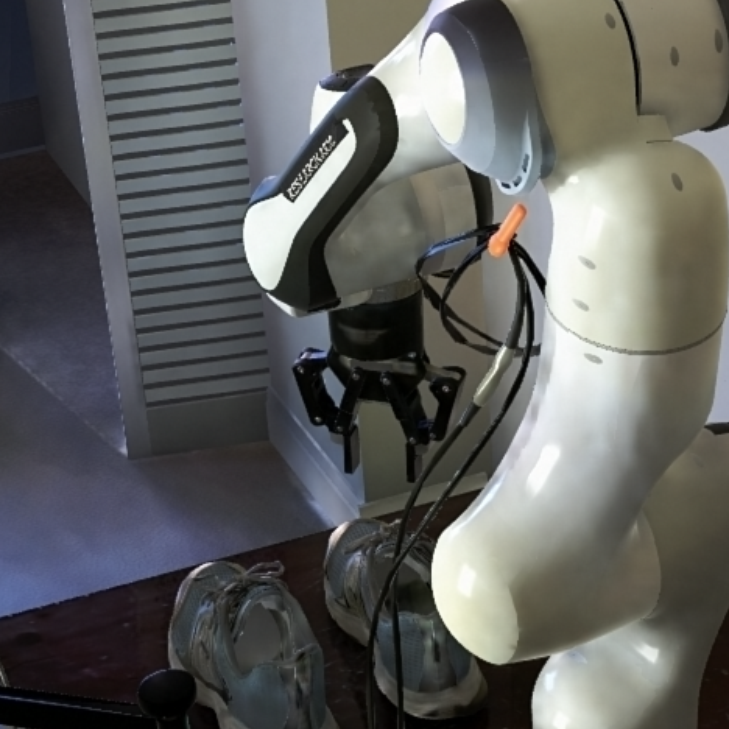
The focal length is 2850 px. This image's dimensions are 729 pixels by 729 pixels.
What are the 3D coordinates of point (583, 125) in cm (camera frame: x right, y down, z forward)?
(12.9, -14.1, 168.6)

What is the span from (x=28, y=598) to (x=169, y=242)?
22.20 inches

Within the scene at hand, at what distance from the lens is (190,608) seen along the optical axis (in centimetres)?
239.8

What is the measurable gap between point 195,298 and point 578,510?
2.44 metres

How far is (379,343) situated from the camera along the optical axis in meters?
2.22

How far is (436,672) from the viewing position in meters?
2.28

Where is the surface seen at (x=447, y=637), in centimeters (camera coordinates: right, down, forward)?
(6.7, 21.8, 227.5)

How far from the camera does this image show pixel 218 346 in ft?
13.82

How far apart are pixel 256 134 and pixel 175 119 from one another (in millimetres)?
122

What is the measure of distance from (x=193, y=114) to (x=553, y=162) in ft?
7.85

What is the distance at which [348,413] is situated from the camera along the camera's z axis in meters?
2.29

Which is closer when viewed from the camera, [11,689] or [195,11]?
[11,689]

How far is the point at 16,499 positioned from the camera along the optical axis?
165.02 inches

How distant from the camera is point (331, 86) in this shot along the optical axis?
83.86 inches

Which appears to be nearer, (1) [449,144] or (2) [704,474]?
(1) [449,144]

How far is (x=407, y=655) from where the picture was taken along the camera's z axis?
7.475 feet
